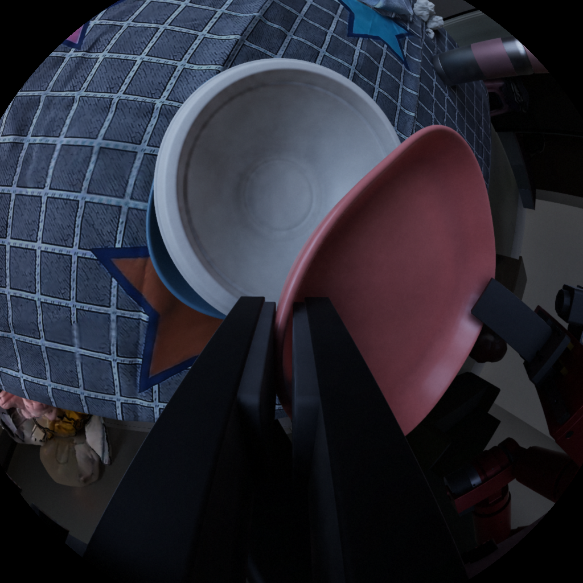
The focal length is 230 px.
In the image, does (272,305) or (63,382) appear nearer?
(272,305)

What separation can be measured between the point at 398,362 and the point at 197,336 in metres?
0.16

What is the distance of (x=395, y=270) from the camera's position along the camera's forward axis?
100mm

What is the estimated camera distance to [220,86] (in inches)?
2.46

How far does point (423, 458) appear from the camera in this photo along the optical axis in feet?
3.46

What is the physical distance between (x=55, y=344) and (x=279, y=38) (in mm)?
359

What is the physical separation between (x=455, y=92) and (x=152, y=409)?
677mm

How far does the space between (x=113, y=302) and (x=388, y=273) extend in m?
0.20

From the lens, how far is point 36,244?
0.10m

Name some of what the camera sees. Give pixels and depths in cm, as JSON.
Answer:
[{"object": "bottle", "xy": [448, 80], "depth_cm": 22.0}]

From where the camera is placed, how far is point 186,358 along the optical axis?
190 mm

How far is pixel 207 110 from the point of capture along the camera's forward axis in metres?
0.07

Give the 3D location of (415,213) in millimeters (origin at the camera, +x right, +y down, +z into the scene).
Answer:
(60, -38, 97)

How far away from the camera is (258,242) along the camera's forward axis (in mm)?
135

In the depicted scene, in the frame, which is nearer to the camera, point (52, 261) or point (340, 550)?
point (340, 550)

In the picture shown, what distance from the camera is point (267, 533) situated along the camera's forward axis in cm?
17.7

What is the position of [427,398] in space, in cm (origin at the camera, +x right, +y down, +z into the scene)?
(8.9, 7.0, 12.3)

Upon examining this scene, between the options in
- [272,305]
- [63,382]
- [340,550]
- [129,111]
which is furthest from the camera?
[63,382]
